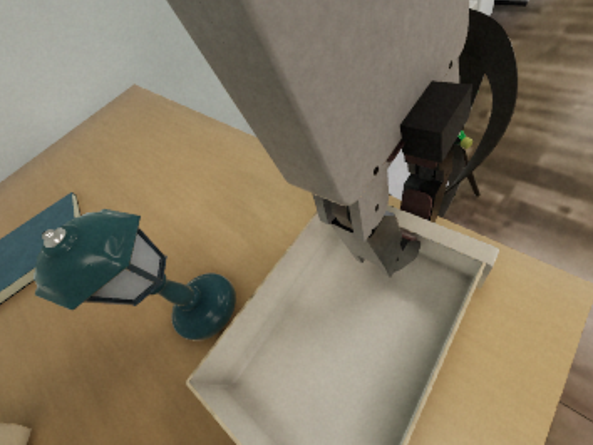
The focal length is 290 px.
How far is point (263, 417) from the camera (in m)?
0.260
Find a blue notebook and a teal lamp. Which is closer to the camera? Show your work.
Blue notebook: pixel (17, 265), depth ~ 45.3 cm
Teal lamp: pixel (84, 250), depth ~ 20.2 cm
Depths: 20.2 < 45.3
Closer: teal lamp
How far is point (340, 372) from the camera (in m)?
0.267
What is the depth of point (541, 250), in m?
1.009
